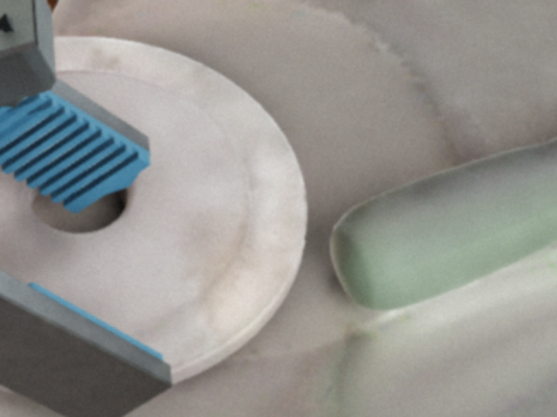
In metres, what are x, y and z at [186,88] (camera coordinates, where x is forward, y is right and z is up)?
(0.823, -0.022, 0.029)

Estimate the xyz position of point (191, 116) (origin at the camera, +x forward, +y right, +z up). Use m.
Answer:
(0.814, -0.021, 0.022)

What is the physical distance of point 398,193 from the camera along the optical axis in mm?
781

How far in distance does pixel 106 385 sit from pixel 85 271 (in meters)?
0.051

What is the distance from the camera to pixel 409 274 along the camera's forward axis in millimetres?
773

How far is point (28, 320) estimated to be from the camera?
2.345 feet

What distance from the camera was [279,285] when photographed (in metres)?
0.786

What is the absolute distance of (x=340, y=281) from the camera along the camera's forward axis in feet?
2.584

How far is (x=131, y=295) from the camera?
2.553 feet

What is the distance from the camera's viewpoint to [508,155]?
2.597 feet

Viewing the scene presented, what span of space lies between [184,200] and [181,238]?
0.012 meters

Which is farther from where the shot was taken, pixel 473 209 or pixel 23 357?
pixel 473 209

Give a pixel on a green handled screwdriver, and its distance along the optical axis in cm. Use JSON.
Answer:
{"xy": [466, 212], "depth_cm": 77.8}

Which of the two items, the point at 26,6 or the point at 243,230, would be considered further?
the point at 243,230

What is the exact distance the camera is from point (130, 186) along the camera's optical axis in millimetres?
799

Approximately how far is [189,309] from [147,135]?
5.1cm
